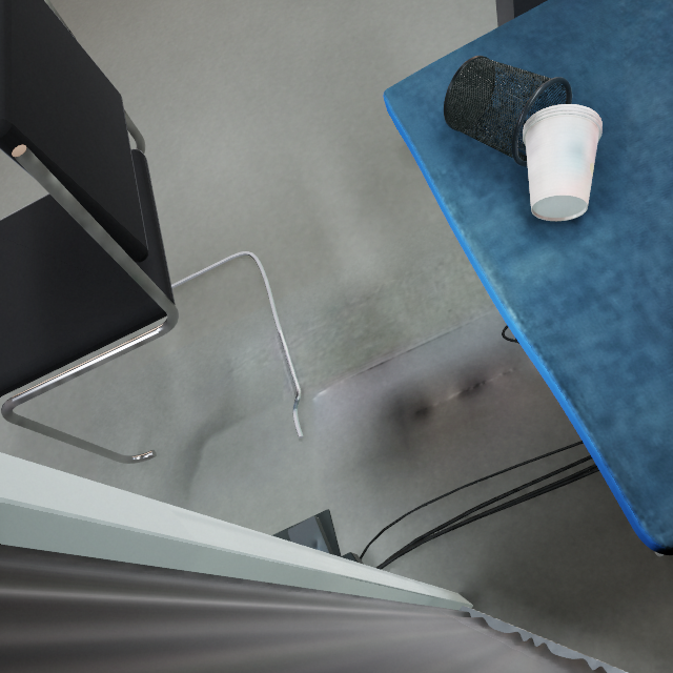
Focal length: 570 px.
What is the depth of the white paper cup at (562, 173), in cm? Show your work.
Physical size ≈ 10.2 cm
Edges: (562, 111), (562, 220)
Apparent size = 220 - 111 = 109 px
Distance = focal length × physical size / apparent size = 570 × 10.2 / 109 = 53.3 cm
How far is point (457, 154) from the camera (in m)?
0.645
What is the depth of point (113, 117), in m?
1.031
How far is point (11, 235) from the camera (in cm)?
124.9
